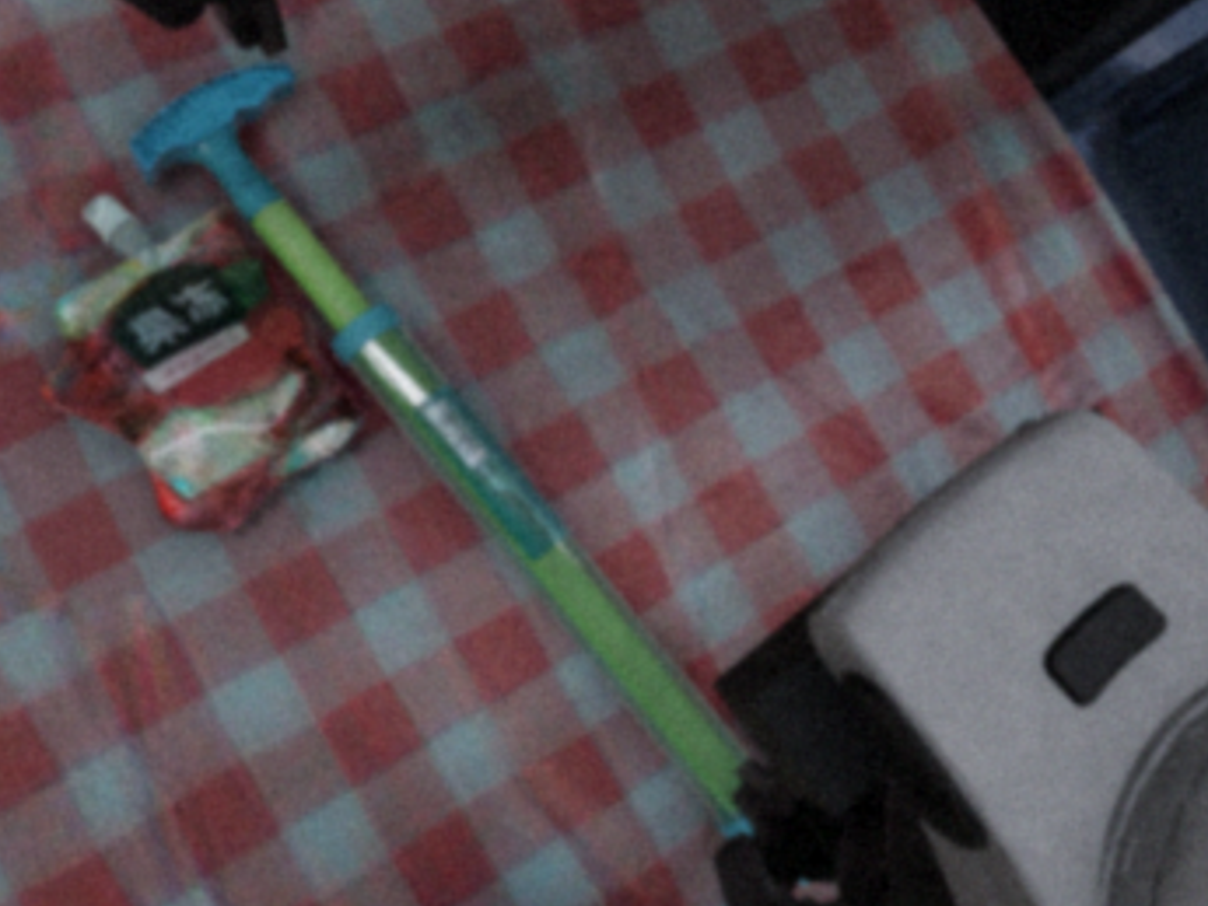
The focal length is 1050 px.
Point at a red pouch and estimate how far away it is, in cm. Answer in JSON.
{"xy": [166, 323], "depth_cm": 40.7}
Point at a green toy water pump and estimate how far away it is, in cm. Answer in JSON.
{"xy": [554, 582], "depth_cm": 42.7}
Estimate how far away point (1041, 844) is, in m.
0.15
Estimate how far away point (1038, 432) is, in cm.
18.3
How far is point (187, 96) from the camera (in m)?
0.43
